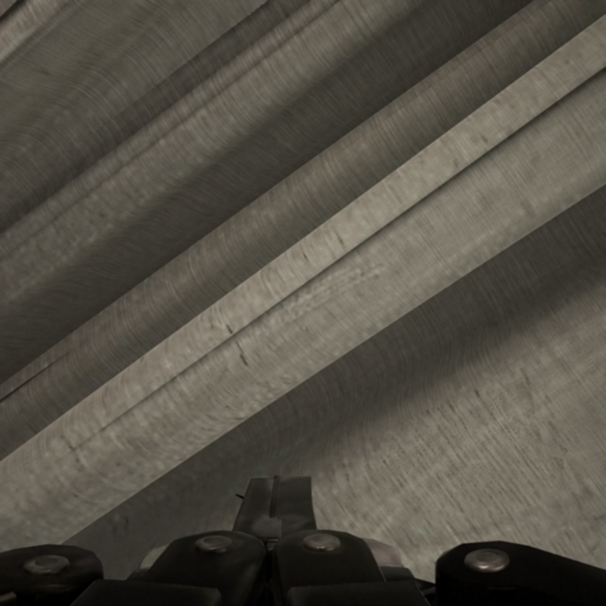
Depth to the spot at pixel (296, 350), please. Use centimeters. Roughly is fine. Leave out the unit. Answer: 38
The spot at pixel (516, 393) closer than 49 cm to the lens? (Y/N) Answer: Y
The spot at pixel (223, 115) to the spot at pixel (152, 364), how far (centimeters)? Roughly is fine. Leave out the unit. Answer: 18
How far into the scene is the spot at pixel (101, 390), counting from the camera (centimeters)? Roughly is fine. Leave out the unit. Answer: 42
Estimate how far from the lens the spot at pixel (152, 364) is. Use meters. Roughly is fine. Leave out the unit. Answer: 0.41
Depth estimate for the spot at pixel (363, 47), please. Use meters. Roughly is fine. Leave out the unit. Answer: 0.49
